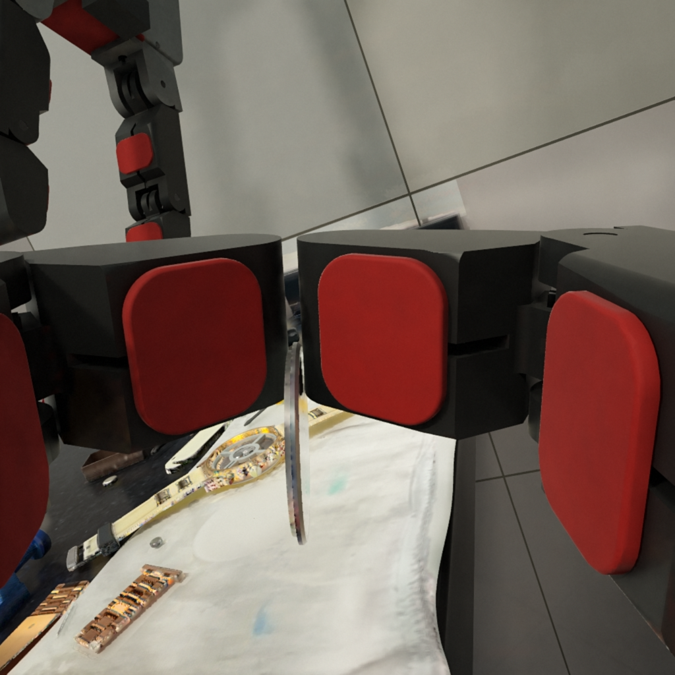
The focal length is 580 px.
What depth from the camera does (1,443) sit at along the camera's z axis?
0.254ft

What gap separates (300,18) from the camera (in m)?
0.72

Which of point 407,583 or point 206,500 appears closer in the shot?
point 407,583

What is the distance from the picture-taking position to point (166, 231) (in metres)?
0.44

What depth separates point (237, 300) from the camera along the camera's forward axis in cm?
12.0

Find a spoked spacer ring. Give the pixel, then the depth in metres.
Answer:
[256, 443], 0.365 metres

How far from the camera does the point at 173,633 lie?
0.782 ft

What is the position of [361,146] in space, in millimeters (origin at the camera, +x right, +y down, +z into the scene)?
(32, -250, 755)

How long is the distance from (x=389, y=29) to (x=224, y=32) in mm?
215

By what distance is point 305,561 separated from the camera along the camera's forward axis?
25.1 centimetres

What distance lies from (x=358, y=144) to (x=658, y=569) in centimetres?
74.5

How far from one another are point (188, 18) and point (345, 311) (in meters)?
0.78

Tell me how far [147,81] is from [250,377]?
1.343 ft

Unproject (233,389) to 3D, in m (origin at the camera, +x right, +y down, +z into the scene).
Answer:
(-0.022, 0.011, 0.124)

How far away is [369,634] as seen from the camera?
19.9 centimetres

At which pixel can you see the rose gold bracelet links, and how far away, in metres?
(101, 626), 0.254 metres

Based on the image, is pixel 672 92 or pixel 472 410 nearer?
pixel 472 410

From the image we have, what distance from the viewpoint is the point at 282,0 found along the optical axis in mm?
715

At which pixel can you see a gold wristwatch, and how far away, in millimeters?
(189, 482), 345 millimeters

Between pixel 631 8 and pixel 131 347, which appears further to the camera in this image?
pixel 631 8
